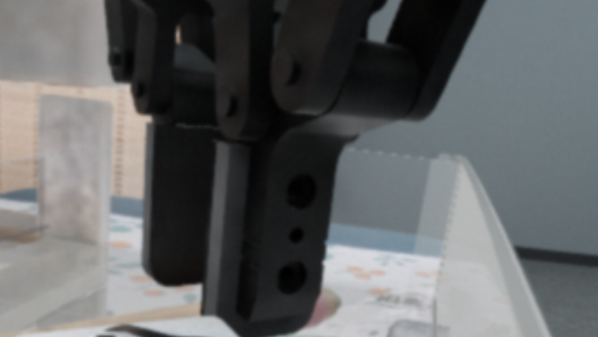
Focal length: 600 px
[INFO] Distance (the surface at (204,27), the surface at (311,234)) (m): 0.08
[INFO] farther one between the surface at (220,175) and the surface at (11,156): surface at (11,156)
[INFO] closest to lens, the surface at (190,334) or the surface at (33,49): surface at (190,334)
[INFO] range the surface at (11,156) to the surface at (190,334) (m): 1.07
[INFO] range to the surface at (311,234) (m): 0.11
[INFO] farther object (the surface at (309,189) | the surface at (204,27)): surface at (204,27)
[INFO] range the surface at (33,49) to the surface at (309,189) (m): 0.09
